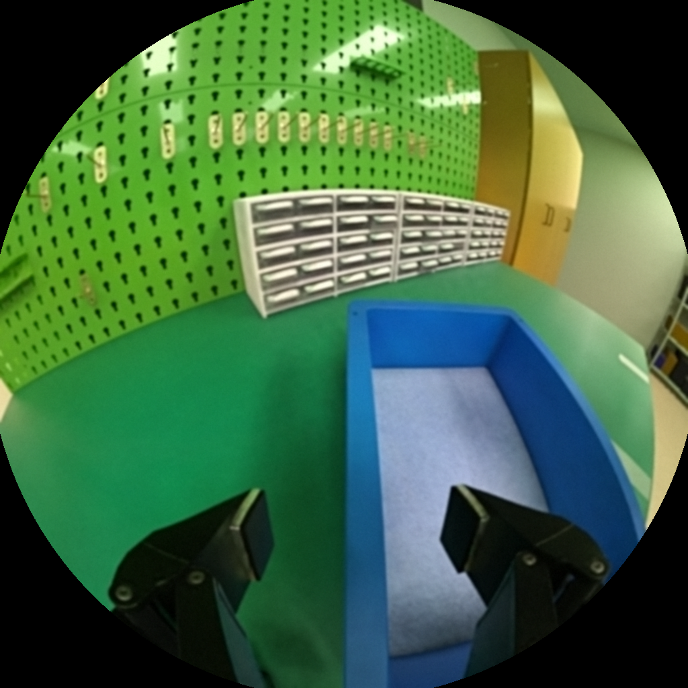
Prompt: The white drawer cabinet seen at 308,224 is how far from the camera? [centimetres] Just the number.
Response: 39.5

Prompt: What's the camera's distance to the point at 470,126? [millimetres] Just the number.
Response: 597

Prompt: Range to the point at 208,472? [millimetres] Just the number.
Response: 208

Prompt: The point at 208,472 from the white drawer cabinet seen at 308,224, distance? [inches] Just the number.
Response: 15.9

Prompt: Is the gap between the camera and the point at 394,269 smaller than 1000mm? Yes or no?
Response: Yes.

